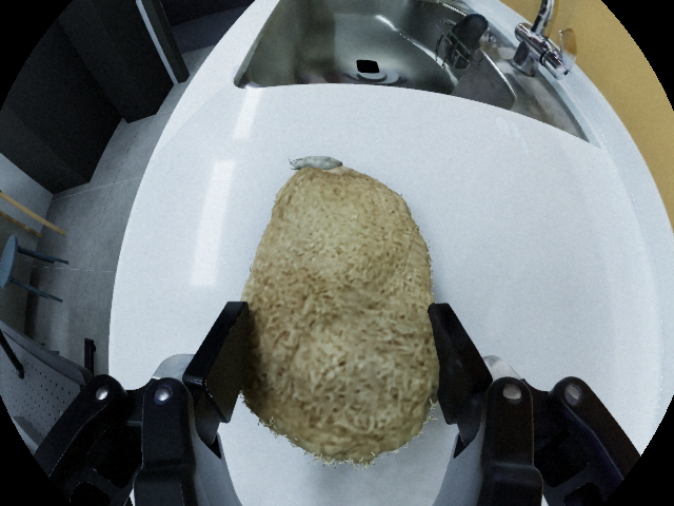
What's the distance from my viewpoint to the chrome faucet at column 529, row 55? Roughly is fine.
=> Around 24 centimeters
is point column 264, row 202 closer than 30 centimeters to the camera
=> Yes
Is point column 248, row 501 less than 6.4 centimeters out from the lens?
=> No
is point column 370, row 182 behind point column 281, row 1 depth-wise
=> No
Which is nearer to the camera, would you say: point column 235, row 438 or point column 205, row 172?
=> Point column 235, row 438
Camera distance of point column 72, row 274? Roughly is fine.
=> Around 96 centimeters
